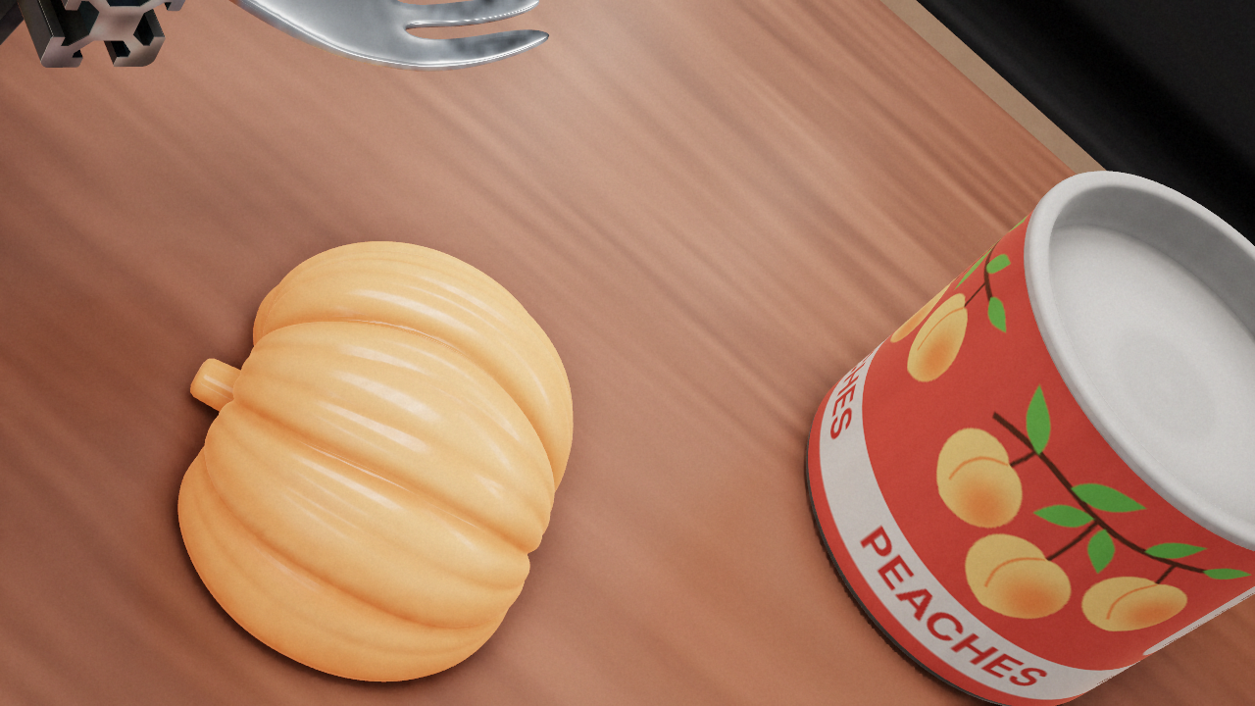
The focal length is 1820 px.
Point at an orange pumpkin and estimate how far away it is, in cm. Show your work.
Pixel: (306, 481)
Opposite edges: (288, 656), (450, 256)
Span in the image = sqrt((450 - 288)**2 + (656 - 256)**2) = 432 px
True span ~ 5.4 cm
Depth = focal length * true span / span in the image = 1820 * 5.4 / 432 = 22.8 cm
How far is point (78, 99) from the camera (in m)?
0.252
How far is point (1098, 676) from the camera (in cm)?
27.6
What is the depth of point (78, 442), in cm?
22.3
